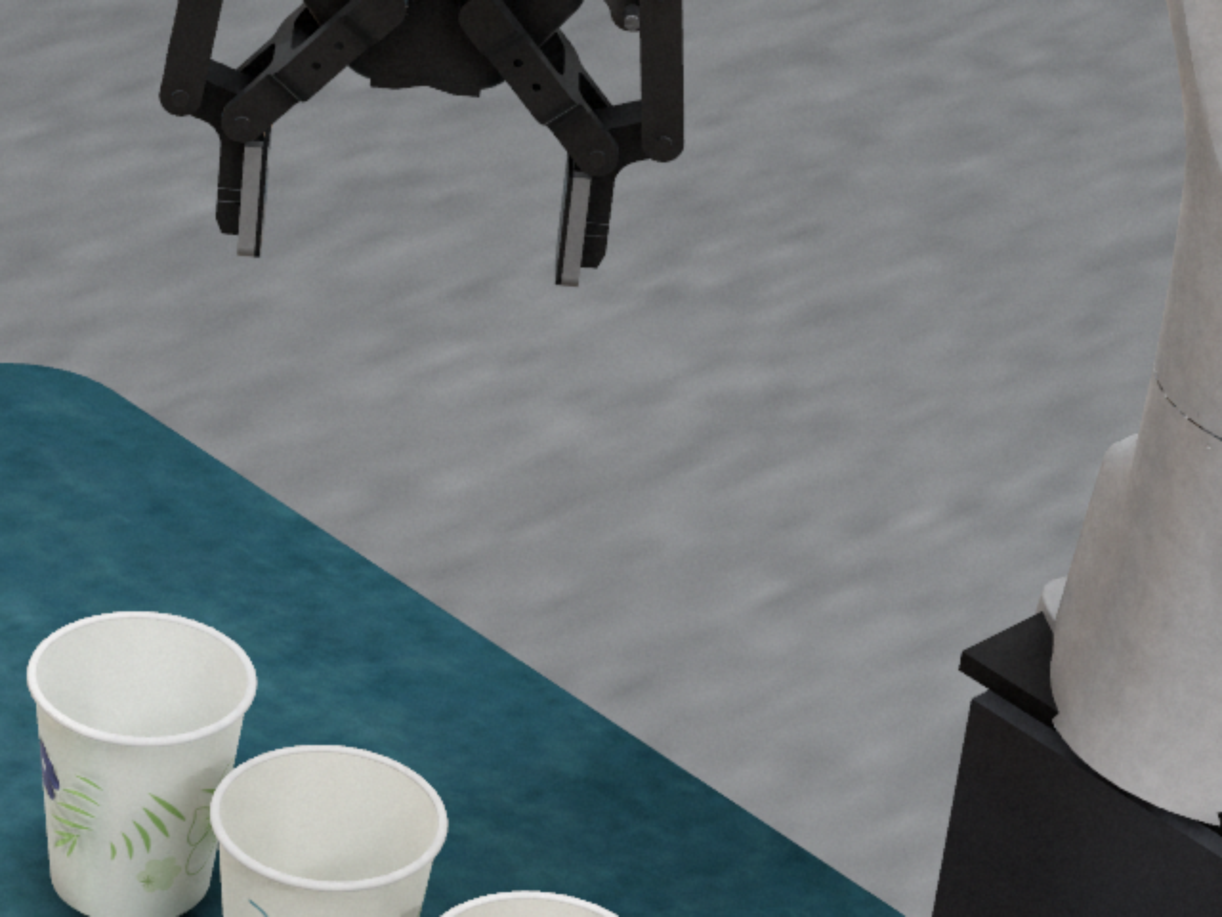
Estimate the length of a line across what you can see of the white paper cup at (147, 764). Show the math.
Physical size ≈ 6.1 cm
Opposite edges: (42, 764), (232, 764)
Apparent size = 232 - 42 = 190 px
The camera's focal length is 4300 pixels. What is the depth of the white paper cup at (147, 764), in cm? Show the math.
Depth = focal length × physical size / apparent size = 4300 × 6.1 / 190 = 138.1 cm
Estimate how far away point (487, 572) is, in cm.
291.6
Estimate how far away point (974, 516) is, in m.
3.042
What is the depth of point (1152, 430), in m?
1.493
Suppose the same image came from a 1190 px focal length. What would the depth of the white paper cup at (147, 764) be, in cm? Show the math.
Depth = focal length × physical size / apparent size = 1190 × 6.1 / 190 = 38.2 cm
